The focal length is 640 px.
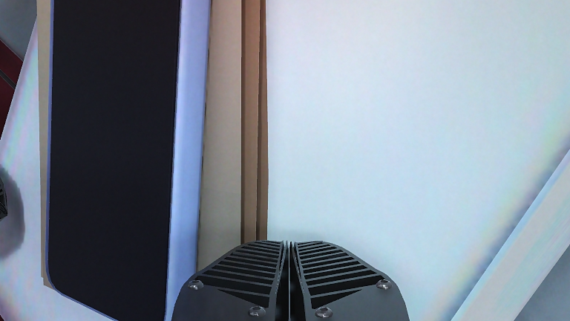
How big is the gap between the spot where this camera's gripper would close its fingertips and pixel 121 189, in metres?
0.069

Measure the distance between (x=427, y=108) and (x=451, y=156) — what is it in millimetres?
15

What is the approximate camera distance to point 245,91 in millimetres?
207

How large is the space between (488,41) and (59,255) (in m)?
0.178

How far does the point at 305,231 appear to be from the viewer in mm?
203

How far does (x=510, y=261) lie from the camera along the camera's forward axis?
0.180 m

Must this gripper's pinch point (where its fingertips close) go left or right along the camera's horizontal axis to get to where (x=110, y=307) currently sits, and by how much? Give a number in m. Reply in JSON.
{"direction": "left", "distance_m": 0.064}

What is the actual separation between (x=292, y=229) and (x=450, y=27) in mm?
80

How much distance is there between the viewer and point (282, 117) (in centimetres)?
20.6

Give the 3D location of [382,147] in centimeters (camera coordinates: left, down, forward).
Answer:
(-2.8, -0.4, 18.4)

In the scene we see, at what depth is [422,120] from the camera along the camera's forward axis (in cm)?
17.6

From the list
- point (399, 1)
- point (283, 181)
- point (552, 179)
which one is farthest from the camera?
point (283, 181)

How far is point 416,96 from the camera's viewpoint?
17.7 centimetres

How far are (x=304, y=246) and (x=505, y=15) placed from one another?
0.269 feet

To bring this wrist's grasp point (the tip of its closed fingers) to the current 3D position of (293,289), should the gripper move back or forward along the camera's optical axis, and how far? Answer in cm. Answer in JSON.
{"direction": "back", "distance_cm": 1.9}

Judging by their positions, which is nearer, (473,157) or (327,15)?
(473,157)

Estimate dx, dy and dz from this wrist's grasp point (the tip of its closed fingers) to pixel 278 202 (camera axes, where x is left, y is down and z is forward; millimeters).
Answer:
(3, -22, 13)

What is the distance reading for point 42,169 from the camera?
27.8cm

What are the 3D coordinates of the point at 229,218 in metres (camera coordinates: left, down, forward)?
(0.018, 0.019, 0.208)

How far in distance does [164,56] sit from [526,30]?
108 mm

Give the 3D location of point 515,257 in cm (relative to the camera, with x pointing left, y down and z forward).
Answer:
(-6.6, 2.8, 18.2)

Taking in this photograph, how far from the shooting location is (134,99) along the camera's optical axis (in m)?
0.214

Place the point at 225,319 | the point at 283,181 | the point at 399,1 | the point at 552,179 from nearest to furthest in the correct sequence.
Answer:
the point at 225,319 → the point at 552,179 → the point at 399,1 → the point at 283,181

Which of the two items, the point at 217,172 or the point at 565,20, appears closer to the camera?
the point at 565,20

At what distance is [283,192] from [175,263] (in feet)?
0.139

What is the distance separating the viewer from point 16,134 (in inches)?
12.10

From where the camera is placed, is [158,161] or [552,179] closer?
[552,179]
